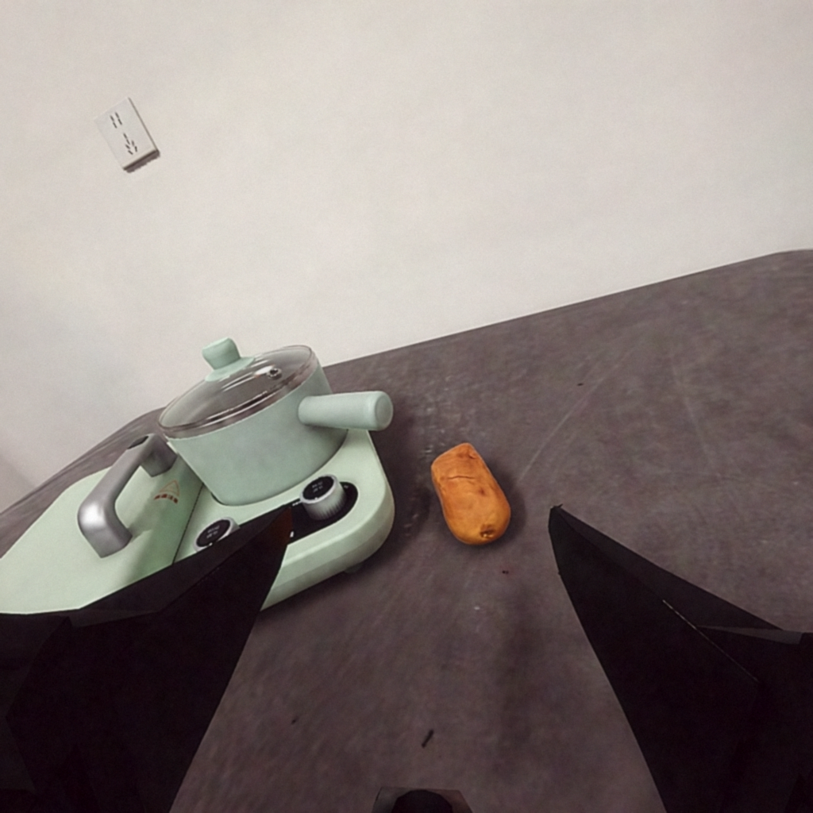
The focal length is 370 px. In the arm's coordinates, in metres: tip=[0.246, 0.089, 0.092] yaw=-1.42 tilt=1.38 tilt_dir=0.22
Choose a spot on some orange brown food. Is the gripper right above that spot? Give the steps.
Orange brown food: pixel (483, 522)
Spot straight below the gripper: (502, 718)
Error right in the picture: about 0.013 m, after correcting for the viewing angle (in raw pixels, the point is left of the landing spot)
Error up in the picture: about 0.100 m
Picture right, in the arm's axes = (cos(yaw), sin(yaw)) = (cos(-1.42), sin(-1.42)) = (0.150, -0.989)
Picture up, in the arm's axes = (-sin(yaw), cos(yaw)) = (0.989, 0.150)
Move = error right * picture right + error up * picture up = 0.013 * (0.150, -0.989) + 0.100 * (0.989, 0.150) = (0.101, 0.002) m
Target = tip + move = (0.246, 0.089) + (0.101, 0.002) = (0.347, 0.091) m
Distance to move = sqrt(0.101^2 + 0.002^2) = 0.101 m
Lined up (within 0.02 m)? 0.101 >= 0.02, so no
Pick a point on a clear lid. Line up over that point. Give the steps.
Clear lid: pixel (205, 400)
Spot straight below the gripper: (502, 718)
Error right in the picture: about -0.189 m
Error up in the picture: about 0.183 m
Picture right, in the arm's axes = (cos(yaw), sin(yaw)) = (cos(-1.42), sin(-1.42)) = (0.150, -0.989)
Picture up, in the arm's axes = (-sin(yaw), cos(yaw)) = (0.989, 0.150)
Move = error right * picture right + error up * picture up = -0.189 * (0.150, -0.989) + 0.183 * (0.989, 0.150) = (0.153, 0.214) m
Target = tip + move = (0.246, 0.089) + (0.153, 0.214) = (0.399, 0.303) m
Distance to move = sqrt(0.153^2 + 0.214^2) = 0.263 m
Already lined up (within 0.02 m)? 0.263 >= 0.02, so no
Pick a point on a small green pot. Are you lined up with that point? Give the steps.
Small green pot: pixel (313, 423)
Spot straight below the gripper: (502, 718)
Error right in the picture: about -0.111 m
Error up in the picture: about 0.187 m
Picture right, in the arm's axes = (cos(yaw), sin(yaw)) = (cos(-1.42), sin(-1.42)) = (0.150, -0.989)
Picture up, in the arm's axes = (-sin(yaw), cos(yaw)) = (0.989, 0.150)
Move = error right * picture right + error up * picture up = -0.111 * (0.150, -0.989) + 0.187 * (0.989, 0.150) = (0.168, 0.138) m
Target = tip + move = (0.246, 0.089) + (0.168, 0.138) = (0.414, 0.227) m
Distance to move = sqrt(0.168^2 + 0.138^2) = 0.217 m
Lined up (within 0.02 m)? 0.217 >= 0.02, so no
